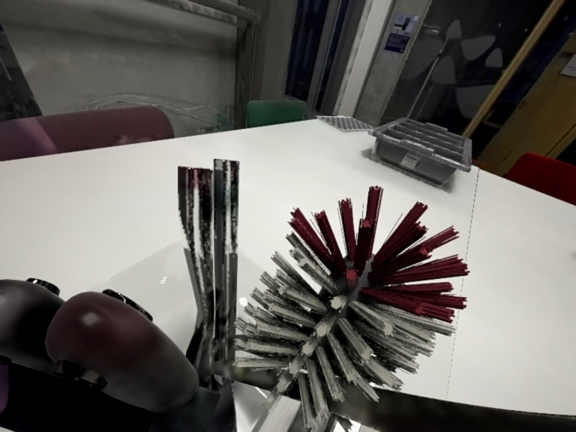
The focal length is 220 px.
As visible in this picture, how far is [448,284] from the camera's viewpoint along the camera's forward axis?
76mm

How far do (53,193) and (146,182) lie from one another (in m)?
0.13

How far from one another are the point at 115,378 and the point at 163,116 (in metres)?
0.86

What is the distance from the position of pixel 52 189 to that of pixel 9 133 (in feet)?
0.84

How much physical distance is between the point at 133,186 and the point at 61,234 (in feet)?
0.47

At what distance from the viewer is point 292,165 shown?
0.64m

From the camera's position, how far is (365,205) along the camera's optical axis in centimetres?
54.0

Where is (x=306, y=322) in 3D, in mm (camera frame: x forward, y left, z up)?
(72, -6, -35)

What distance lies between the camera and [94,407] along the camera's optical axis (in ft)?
0.31

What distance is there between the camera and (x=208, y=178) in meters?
0.11

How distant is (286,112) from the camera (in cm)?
122.0

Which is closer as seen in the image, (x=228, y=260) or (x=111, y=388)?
(x=111, y=388)

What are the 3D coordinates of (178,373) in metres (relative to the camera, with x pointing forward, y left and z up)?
(0.066, 0.033, -0.047)

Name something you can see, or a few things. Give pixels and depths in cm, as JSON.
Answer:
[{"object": "grey cutlery tray", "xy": [414, 138], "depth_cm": 78.6}, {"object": "checkered sheet", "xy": [350, 125], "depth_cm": 114.3}, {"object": "dark rounded utensil", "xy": [82, 331], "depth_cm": 4.4}, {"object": "dish brush", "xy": [332, 344], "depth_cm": 7.0}]

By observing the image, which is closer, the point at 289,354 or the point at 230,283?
the point at 289,354

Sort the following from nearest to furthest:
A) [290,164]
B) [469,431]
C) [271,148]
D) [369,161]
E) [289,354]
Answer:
1. [469,431]
2. [289,354]
3. [290,164]
4. [271,148]
5. [369,161]

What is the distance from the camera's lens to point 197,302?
11.8 cm

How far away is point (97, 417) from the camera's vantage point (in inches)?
3.61
